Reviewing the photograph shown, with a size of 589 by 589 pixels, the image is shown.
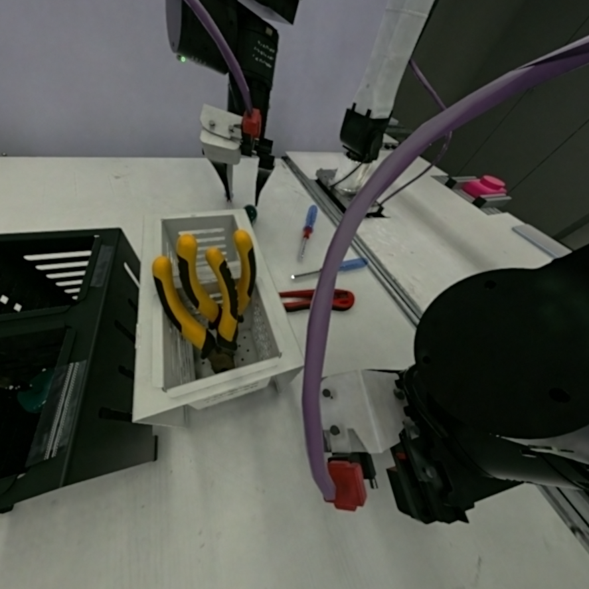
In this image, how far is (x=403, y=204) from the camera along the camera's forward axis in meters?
0.615

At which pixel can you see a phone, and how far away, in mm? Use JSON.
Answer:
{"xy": [558, 250], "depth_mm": 611}

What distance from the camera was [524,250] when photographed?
597mm

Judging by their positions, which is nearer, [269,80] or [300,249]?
[269,80]

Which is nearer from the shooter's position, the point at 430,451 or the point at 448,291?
the point at 448,291

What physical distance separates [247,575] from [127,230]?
47.1cm

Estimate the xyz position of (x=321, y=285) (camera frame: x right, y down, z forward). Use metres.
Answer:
(0.008, -0.003, 0.069)

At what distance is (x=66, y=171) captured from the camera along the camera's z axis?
38.7cm

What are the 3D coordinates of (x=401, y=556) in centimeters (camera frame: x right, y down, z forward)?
(9.3, 23.7, 20.3)

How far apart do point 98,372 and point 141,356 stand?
1.13 inches

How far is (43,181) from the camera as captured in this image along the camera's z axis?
355 mm

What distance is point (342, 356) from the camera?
0.979ft

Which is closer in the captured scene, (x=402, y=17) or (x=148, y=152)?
(x=402, y=17)

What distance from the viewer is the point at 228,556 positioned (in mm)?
172

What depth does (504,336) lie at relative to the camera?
75mm

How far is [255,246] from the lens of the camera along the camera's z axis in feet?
0.657

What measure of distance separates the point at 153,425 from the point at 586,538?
0.491 metres

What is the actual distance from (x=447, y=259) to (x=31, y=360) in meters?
0.664
